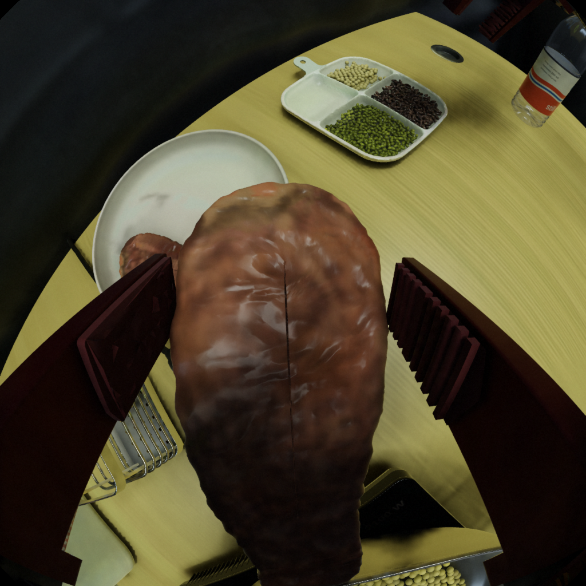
the clear water bottle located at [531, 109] forward separation from the gripper tips along the tool axis: 9 inches.
sideways move to the clear water bottle: Right 13 inches.
Image vertical correction to aim the gripper at the silver wire basket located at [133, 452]: Down.
the silver wire basket sideways correction: Left 6 inches.
tool tip to the silver wire basket along axis: 2 inches.
wrist-cam vertical offset from the tool axis to the clear water bottle: Up 7 inches.
